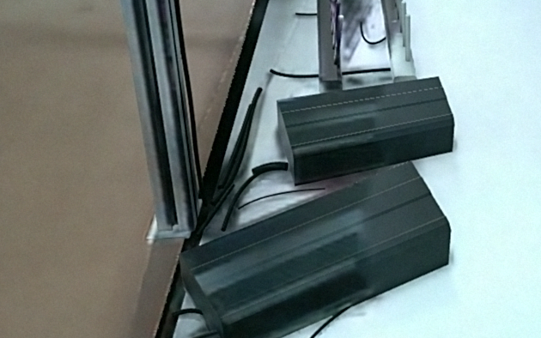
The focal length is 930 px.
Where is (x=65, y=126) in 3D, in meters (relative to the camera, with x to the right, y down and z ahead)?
(-0.280, -0.058, 1.290)

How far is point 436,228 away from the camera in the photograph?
3.329 ft

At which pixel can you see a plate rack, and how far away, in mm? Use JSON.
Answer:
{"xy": [329, 51], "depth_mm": 1389}

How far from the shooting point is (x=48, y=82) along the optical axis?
54.43 inches

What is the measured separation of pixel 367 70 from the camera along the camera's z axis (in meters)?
1.378

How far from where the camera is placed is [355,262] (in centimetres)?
98.0

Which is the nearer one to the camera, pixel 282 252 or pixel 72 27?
pixel 282 252

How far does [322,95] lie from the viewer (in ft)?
4.094

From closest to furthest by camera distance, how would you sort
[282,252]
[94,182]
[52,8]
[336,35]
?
[282,252]
[94,182]
[336,35]
[52,8]

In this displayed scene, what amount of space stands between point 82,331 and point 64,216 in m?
0.195

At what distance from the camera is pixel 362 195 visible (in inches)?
41.98

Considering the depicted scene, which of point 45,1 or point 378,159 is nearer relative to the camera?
point 378,159

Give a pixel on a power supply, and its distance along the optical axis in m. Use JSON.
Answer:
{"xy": [340, 119], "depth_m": 1.201}

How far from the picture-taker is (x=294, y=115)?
3.975 feet

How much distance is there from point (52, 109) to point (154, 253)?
354 mm

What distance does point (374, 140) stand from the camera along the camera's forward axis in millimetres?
1170

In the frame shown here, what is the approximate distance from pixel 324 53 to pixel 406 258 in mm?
468

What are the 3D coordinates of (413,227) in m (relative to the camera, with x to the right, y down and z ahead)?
(0.156, 0.064, 1.017)

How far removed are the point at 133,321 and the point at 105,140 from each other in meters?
0.340
